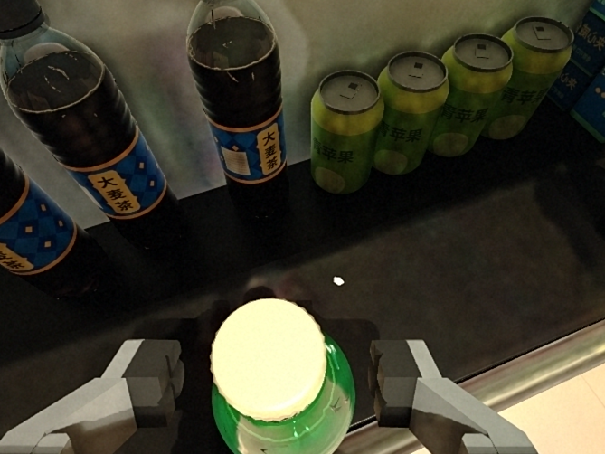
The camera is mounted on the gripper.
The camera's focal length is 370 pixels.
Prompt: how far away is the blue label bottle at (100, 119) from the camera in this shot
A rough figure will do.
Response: about 24 centimetres

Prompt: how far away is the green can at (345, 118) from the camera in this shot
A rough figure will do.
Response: about 32 centimetres

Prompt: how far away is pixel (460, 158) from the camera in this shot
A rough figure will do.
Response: about 43 centimetres

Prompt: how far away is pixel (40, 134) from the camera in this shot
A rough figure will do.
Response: about 23 centimetres

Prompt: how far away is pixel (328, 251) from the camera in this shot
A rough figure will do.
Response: about 37 centimetres

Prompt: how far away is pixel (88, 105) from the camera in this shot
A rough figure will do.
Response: about 23 centimetres

